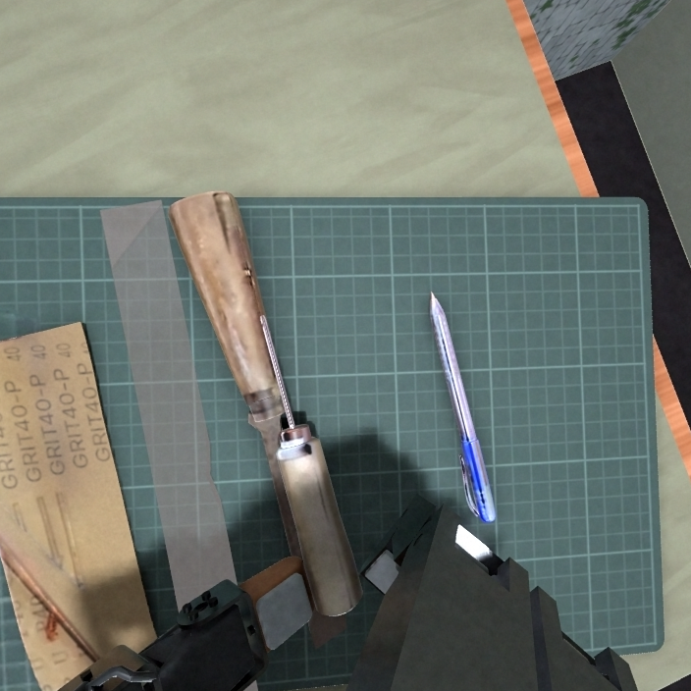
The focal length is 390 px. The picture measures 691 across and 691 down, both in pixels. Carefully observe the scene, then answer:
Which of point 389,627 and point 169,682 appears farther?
point 169,682

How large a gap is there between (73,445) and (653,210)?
1.403 meters

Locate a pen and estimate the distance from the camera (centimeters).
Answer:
[453,372], 23.7 centimeters

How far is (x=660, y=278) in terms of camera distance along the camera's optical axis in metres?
1.084

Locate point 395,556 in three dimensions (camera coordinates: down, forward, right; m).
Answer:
(0.075, 0.136, 0.018)

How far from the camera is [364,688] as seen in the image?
0.076 m

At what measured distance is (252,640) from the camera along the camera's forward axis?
0.560 feet

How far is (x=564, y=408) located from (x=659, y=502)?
0.295 ft

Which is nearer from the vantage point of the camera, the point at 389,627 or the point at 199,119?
the point at 389,627

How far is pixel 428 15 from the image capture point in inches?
10.08

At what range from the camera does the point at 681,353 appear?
1.083 meters

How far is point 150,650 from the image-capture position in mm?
149

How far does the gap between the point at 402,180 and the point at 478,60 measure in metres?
0.095

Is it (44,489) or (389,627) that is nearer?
(389,627)

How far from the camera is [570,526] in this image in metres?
0.247

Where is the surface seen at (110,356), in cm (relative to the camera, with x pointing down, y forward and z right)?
(0.7, 22.7, -13.8)

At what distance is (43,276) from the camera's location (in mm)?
226

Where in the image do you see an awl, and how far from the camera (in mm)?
(322, 563), 180 mm

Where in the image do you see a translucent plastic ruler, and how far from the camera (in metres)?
[159,346], 0.229 metres

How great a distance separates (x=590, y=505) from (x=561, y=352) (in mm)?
101
